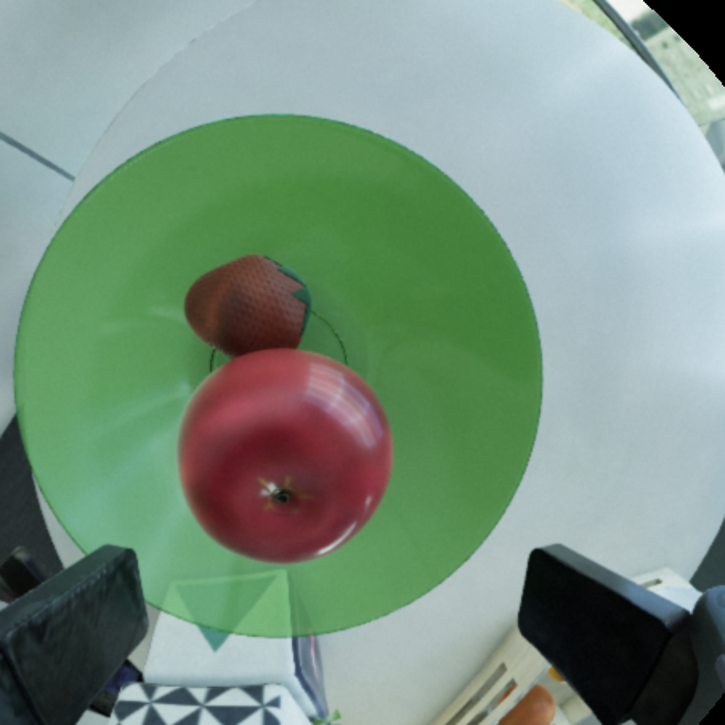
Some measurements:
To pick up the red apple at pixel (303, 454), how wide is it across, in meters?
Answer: 0.064 m
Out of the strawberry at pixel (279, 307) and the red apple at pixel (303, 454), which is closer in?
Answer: the red apple
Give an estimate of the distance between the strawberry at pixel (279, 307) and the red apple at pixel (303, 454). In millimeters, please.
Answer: 55 mm
